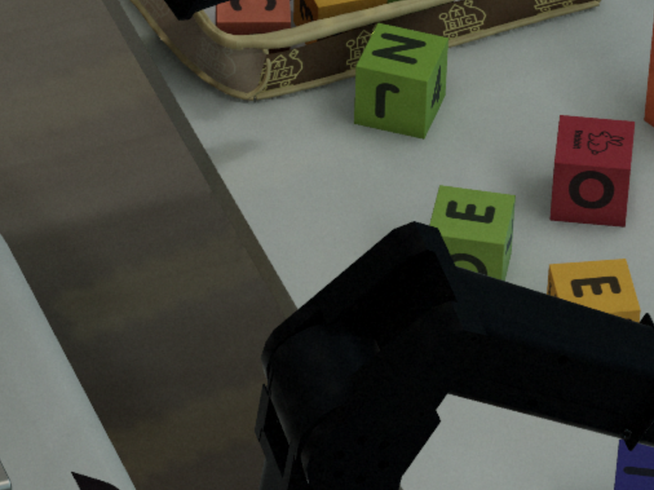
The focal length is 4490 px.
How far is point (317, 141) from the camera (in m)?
2.978
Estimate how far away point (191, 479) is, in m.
3.818
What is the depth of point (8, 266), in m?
2.874
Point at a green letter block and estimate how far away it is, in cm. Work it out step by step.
Position in the image: (398, 70)
Opposite edges: (389, 131), (411, 29)
Apparent size = √((411 − 389)² + (131 − 29)²) = 104 px
Actual size ≈ 6.9 cm
Depth = focal length × actual size ÷ apparent size = 4490 × 6.9 ÷ 104 = 297.9 cm
